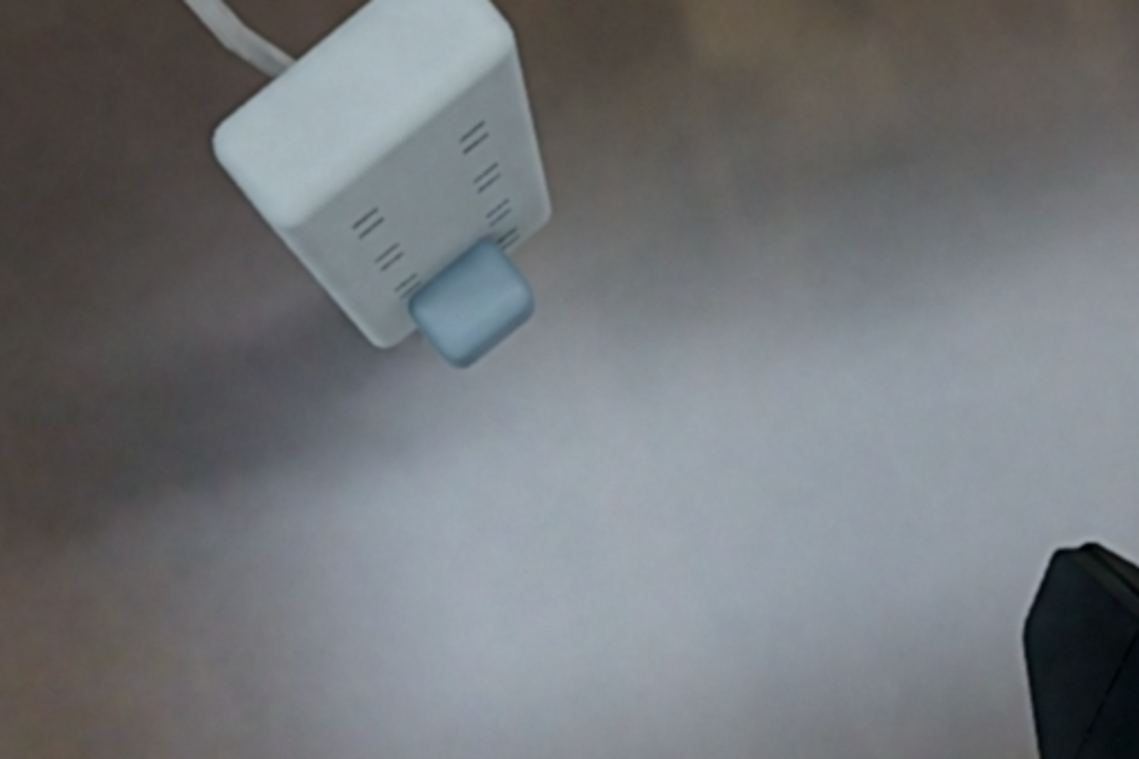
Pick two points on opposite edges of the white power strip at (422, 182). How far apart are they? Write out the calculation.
Physical size ≈ 6.9 cm
Edges: (313, 272), (526, 98)
Size in pixels = √((526 − 313)² + (272 − 98)²) = 275 px
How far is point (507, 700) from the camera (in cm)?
78.1
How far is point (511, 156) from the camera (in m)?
0.58
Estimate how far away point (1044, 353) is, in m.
0.80
